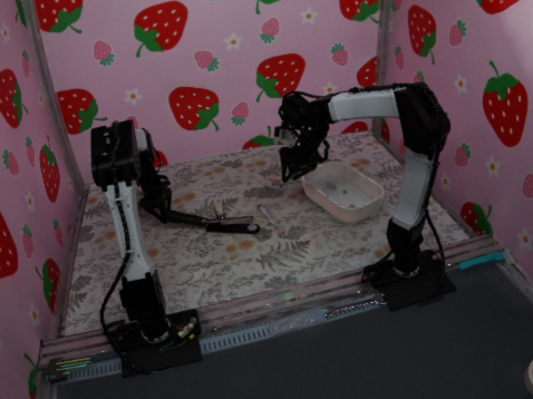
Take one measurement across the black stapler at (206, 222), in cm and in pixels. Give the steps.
Physical size ≈ 26.8 cm
Endpoints: (167, 219), (259, 226)
Apparent size = √((259 − 167)² + (226 − 219)²) = 92 px
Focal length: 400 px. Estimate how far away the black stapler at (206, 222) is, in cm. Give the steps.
Distance = focal length × physical size ÷ apparent size = 400 × 26.8 ÷ 92 = 116.5 cm
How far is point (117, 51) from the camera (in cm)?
111.6
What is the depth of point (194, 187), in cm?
128.5
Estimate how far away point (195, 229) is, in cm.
112.3
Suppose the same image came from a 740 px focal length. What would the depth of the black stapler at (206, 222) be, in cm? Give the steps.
Distance = focal length × physical size ÷ apparent size = 740 × 26.8 ÷ 92 = 215.6 cm
